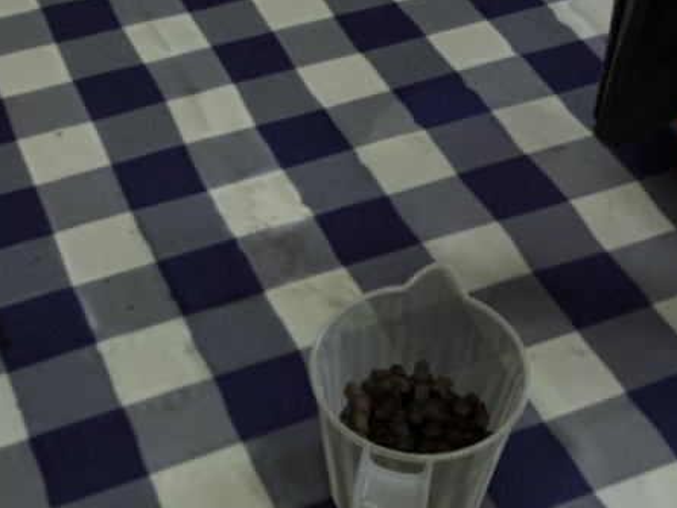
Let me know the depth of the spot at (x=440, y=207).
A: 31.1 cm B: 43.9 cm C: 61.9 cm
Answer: C
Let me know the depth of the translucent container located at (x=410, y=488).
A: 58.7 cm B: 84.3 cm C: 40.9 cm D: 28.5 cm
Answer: C
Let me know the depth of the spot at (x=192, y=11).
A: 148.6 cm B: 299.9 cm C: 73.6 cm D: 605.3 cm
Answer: C
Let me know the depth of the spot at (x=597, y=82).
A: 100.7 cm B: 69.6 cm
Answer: B
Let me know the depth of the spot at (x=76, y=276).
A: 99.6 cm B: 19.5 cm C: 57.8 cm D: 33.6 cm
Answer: C
